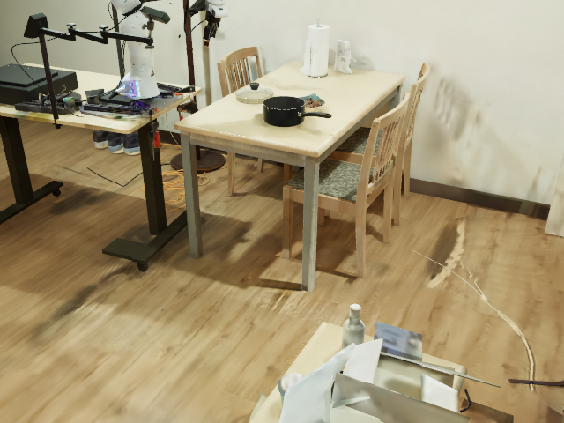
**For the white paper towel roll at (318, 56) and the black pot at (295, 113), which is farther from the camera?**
That's the white paper towel roll.

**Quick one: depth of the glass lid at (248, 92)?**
I'd estimate 327 cm.

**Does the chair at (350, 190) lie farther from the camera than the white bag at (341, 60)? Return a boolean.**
False

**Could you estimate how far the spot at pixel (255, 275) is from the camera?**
321 cm.

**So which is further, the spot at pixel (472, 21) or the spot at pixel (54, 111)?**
The more distant is the spot at pixel (472, 21).

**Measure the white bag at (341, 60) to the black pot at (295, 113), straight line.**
Estimated: 97 cm.

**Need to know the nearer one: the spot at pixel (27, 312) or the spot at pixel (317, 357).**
The spot at pixel (317, 357) is closest.

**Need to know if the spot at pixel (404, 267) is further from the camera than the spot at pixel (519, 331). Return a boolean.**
True

